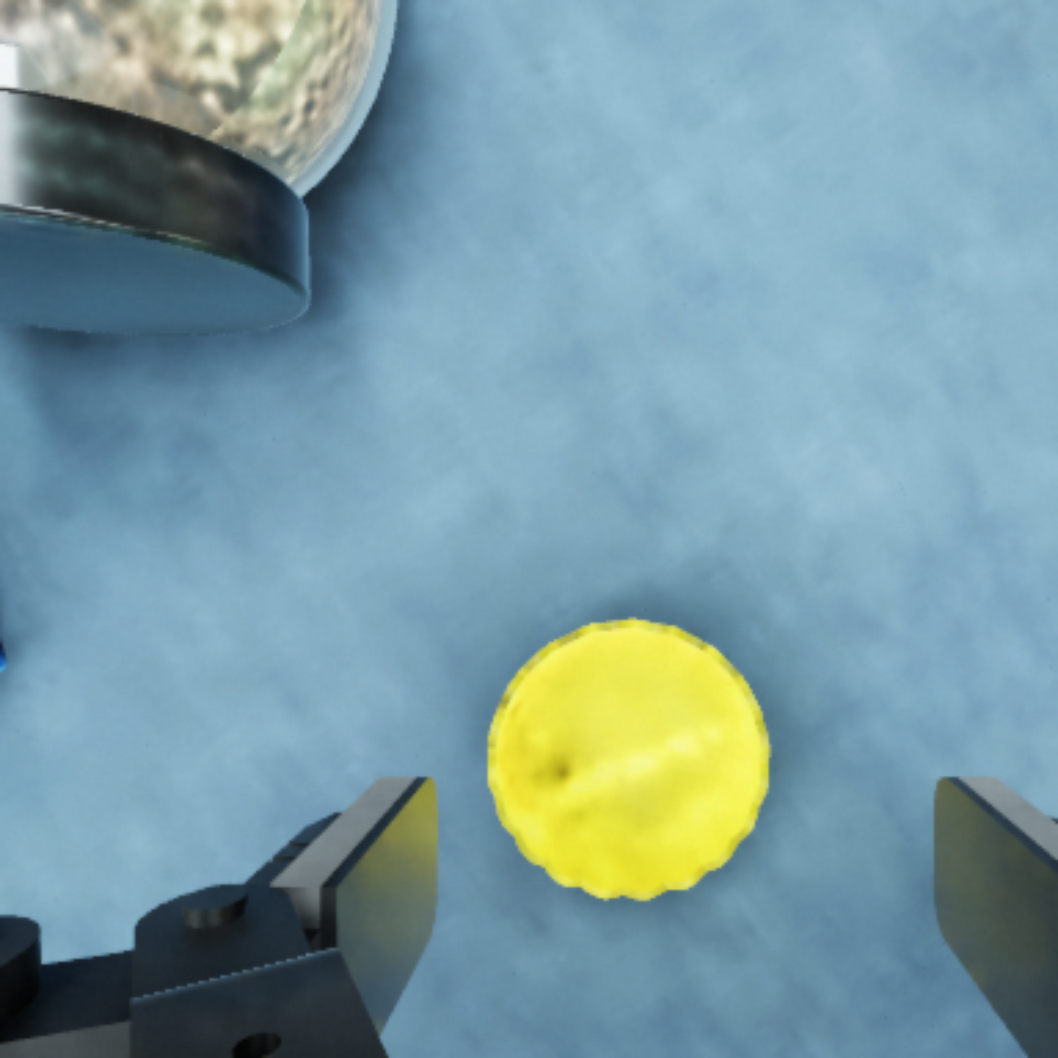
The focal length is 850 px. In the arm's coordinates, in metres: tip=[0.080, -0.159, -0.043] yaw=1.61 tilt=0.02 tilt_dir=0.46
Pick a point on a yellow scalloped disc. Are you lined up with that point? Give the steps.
Yellow scalloped disc: pixel (668, 717)
Where the gripper would land: (672, 747)
Error right in the picture ≈ -0.001 m
Error up in the picture ≈ 0.006 m
Picture right, in the arm's axes = (cos(yaw), sin(yaw)) = (cos(1.61), sin(1.61)) = (-0.039, 0.999)
Picture up, in the arm's axes = (-sin(yaw), cos(yaw)) = (-0.999, -0.039)
Move = error right × picture right + error up × picture up = -0.001 × (-0.039, 0.999) + 0.006 × (-0.999, -0.039) = (-0.006, -0.001) m
Goal = tip + move = (0.080, -0.159) + (-0.006, -0.001) = (0.074, -0.160) m
Distance to move = √((-0.006)² + (-0.001)²) = 0.006 m
Lined up (within 0.02 m)? 0.006 < 0.02, so yes
